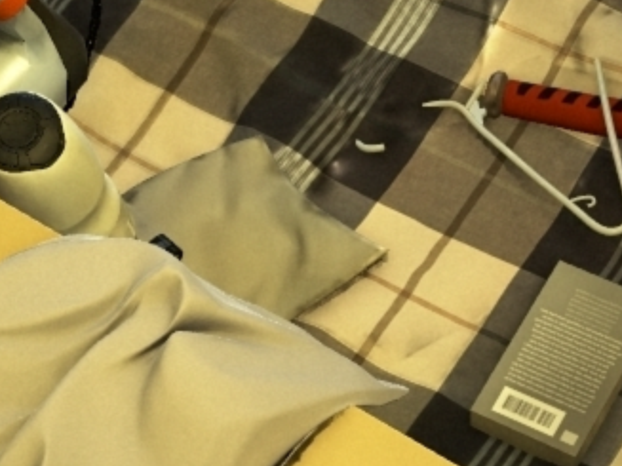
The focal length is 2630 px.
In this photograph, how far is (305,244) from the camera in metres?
2.355

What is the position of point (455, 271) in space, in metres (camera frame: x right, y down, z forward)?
(0.130, 0.034, 2.364)

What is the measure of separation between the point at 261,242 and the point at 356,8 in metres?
0.309

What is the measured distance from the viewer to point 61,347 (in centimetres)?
177.3

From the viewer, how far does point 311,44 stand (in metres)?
2.529

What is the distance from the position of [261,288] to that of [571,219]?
0.296m

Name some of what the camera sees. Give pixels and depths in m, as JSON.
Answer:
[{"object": "grey box", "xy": [560, 352], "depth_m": 2.277}, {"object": "white clothes hanger", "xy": [472, 107], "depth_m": 2.463}]

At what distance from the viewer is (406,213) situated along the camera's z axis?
7.892 ft

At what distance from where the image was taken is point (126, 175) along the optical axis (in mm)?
2444

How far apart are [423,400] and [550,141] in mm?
311

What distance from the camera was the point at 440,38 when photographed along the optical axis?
2.521 meters

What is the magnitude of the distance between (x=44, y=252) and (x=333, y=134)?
0.681 meters

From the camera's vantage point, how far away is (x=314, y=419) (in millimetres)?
1745

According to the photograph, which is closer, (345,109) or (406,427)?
(406,427)

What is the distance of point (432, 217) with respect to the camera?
240.2 centimetres

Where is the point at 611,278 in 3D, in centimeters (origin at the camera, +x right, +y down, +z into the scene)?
(26.9, 4.1, 236.9)

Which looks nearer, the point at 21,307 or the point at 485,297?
the point at 21,307

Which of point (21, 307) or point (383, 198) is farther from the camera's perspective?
point (383, 198)
